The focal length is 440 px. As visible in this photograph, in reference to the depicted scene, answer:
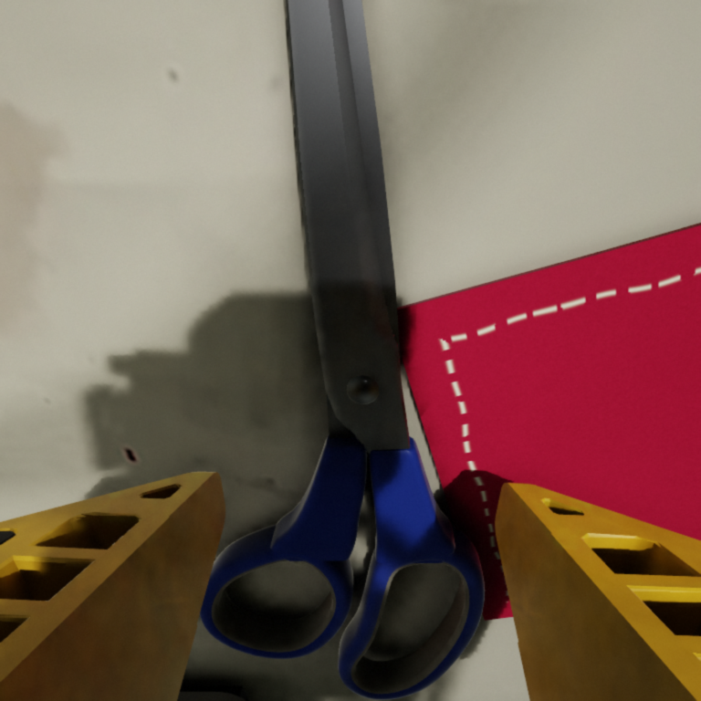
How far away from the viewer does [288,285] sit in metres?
0.09

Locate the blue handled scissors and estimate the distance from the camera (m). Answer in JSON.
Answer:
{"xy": [332, 155], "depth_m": 0.073}

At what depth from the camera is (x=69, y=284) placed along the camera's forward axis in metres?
0.09

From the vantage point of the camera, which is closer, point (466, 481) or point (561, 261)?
point (561, 261)

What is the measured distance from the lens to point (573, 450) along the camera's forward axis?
0.336 ft

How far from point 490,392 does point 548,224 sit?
3.6 centimetres

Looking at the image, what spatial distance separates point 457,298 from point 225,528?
9.0 cm

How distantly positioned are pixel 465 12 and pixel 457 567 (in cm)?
11.4

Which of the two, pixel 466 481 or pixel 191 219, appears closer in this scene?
pixel 191 219

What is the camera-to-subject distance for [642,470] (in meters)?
0.10

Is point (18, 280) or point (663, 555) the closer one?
point (663, 555)

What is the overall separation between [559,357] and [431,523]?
4.8 centimetres

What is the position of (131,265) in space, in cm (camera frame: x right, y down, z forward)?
(-4.4, -1.7, 8.8)

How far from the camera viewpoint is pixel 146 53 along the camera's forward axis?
0.07 meters

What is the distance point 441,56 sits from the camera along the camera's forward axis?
2.74 inches

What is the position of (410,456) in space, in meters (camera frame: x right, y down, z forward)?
(0.013, 0.024, 0.098)

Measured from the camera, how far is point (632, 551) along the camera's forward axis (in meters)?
0.07

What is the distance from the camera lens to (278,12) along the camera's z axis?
0.07 metres
